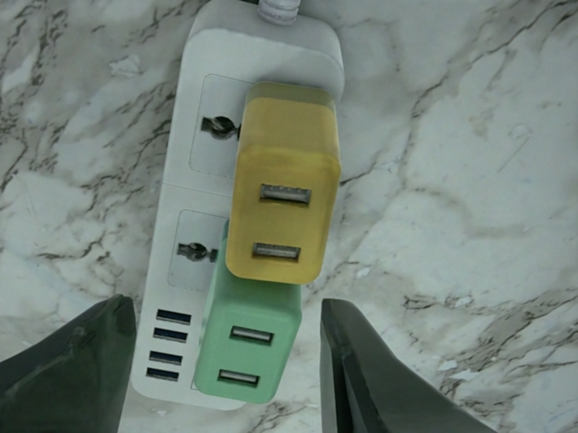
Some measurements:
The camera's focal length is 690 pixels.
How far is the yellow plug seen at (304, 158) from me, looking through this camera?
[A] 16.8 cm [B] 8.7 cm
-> A
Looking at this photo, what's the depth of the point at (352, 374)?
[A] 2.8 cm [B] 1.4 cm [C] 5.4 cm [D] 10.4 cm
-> D
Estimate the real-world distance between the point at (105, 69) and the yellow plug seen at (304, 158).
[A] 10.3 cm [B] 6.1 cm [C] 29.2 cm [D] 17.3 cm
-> A
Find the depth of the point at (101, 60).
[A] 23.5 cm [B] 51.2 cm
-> A
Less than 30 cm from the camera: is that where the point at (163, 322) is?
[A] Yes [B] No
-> A
